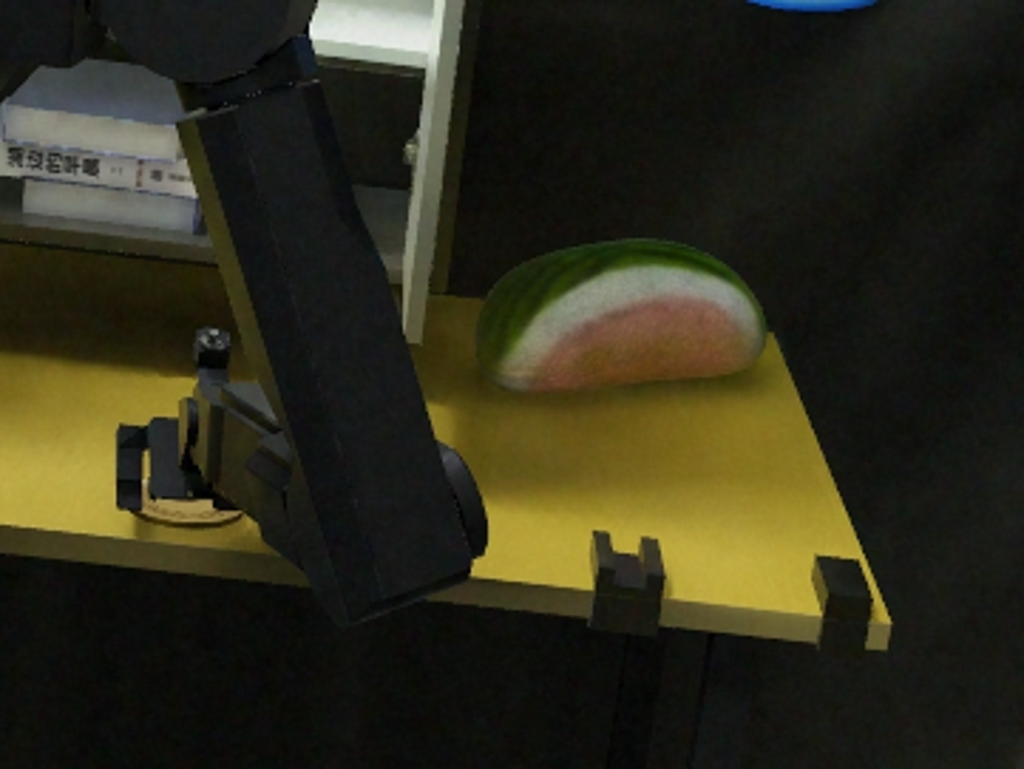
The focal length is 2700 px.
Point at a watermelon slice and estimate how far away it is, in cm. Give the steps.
Pixel: (534, 330)
Endpoints: (474, 331), (754, 297)
Apparent size = sqrt((754 - 474)^2 + (331 - 297)^2) = 282 px
Actual size: about 28.6 cm
Depth = focal length * actual size / apparent size = 2700 * 28.6 / 282 = 273.8 cm
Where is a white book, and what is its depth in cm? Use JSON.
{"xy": [109, 168], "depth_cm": 248.6}
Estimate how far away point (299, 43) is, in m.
1.693
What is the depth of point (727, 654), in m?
2.277
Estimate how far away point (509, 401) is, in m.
2.587
